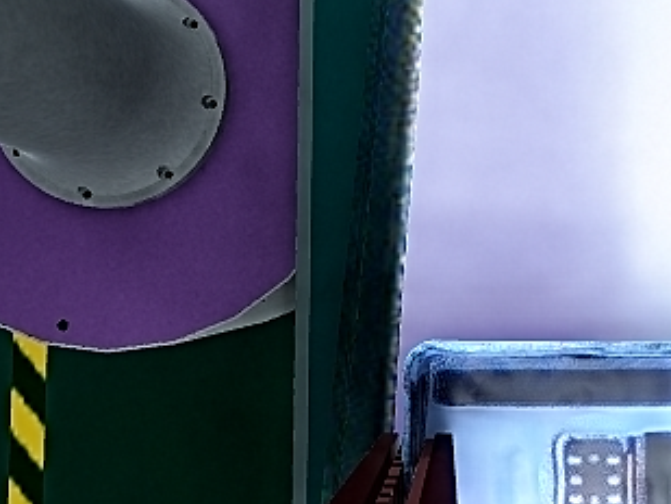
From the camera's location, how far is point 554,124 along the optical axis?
12.8cm

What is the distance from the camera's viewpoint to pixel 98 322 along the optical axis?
660 millimetres

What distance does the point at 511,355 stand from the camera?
0.330ft

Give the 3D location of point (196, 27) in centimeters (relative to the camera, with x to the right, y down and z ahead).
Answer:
(-12.9, -24.4, 64.3)

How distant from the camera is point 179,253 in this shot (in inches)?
25.16

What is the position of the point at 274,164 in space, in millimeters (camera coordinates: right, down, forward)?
(-47, -95, 615)

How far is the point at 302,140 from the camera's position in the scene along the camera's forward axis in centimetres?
15.1

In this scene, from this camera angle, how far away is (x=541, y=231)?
0.420ft

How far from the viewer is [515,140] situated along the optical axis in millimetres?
131

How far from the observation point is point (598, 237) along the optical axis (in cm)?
12.4

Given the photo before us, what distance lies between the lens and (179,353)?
971 millimetres
